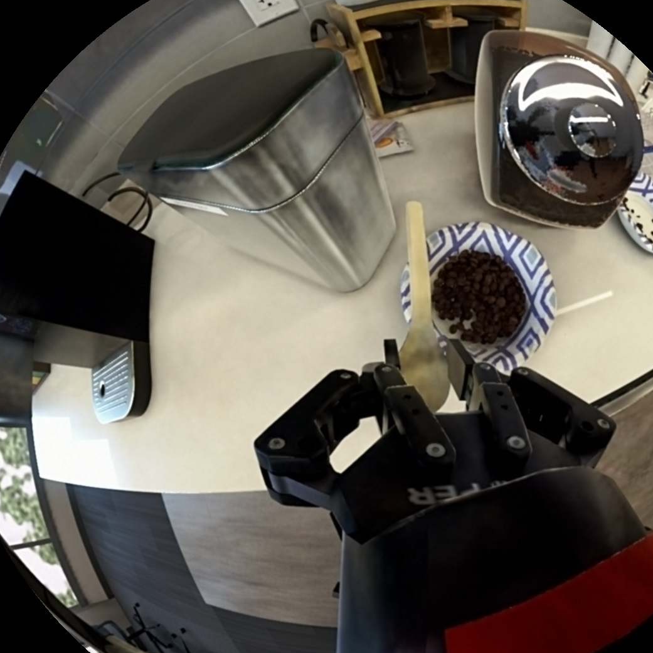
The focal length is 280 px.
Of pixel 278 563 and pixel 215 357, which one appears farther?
pixel 278 563

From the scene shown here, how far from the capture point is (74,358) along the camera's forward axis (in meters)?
0.38

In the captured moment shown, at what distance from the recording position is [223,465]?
0.33 metres

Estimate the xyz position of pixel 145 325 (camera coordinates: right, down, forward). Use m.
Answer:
(-0.324, -0.007, 0.427)

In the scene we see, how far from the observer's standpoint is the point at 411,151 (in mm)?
327

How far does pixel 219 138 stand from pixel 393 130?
1.091ft

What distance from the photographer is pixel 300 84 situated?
4.27 inches

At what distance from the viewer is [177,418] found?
370 millimetres

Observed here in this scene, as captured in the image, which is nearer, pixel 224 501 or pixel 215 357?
pixel 215 357

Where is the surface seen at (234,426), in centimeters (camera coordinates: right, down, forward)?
(-12.1, 12.5, 32.9)

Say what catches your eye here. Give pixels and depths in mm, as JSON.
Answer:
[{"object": "black flanged cylinder", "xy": [401, 70], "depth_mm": 279}, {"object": "bowl", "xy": [640, 209], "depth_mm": 184}, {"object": "coffee machine", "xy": [81, 311], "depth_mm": 308}, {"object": "drip tray", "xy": [129, 376], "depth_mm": 377}, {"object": "steel bin", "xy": [288, 133], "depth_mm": 117}, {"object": "spoon", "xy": [415, 352], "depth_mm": 162}]

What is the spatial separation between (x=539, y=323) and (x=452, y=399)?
0.11 metres

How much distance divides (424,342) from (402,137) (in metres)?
0.34

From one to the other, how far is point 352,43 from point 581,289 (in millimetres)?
419

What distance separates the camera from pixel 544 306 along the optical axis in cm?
20.2

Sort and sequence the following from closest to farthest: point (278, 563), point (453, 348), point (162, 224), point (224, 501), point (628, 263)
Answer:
point (453, 348), point (628, 263), point (162, 224), point (278, 563), point (224, 501)

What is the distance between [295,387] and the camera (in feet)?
1.01

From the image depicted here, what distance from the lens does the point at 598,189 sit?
12.5 cm
